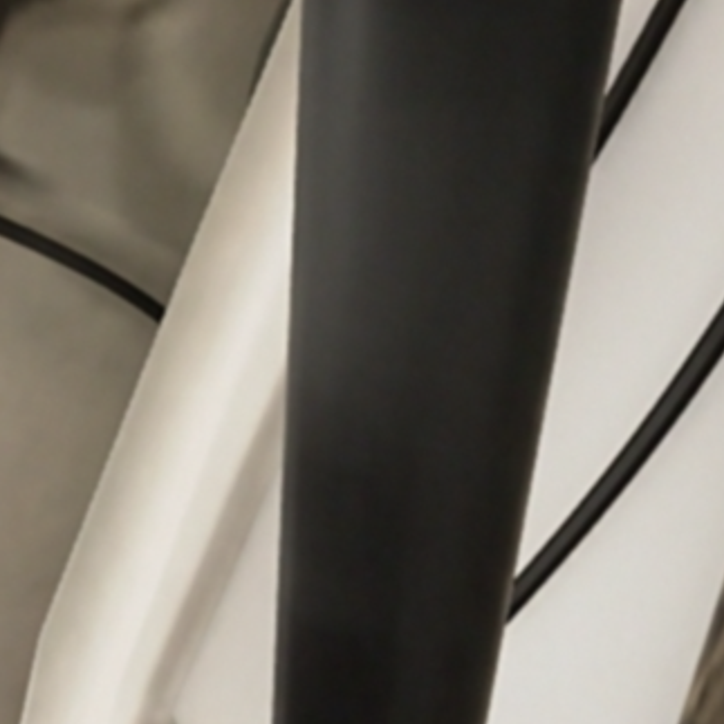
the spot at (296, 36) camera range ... 34.8 centimeters
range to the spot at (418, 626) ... 9.5 centimeters
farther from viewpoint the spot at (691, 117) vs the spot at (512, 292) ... The spot at (691, 117)
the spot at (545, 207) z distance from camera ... 8.3 centimeters
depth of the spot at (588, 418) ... 20.9 centimeters
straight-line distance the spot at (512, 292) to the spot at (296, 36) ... 28.1 centimeters
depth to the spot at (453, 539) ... 9.2 centimeters
